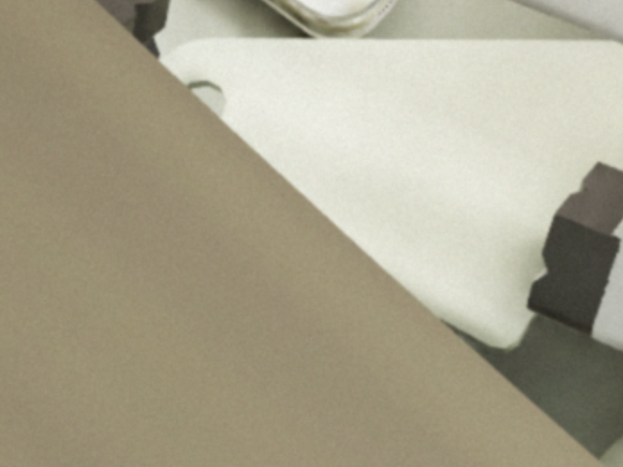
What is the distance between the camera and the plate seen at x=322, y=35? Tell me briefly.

Its depth is about 17.2 inches.

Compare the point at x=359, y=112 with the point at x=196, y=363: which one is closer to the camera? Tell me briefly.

It looks like the point at x=196, y=363 is nearer.

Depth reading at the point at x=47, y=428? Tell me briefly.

Estimated at 5.8 inches.

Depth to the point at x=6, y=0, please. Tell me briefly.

Somewhere near 6.3 inches.

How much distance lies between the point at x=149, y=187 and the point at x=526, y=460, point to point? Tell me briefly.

About 1.3 inches.

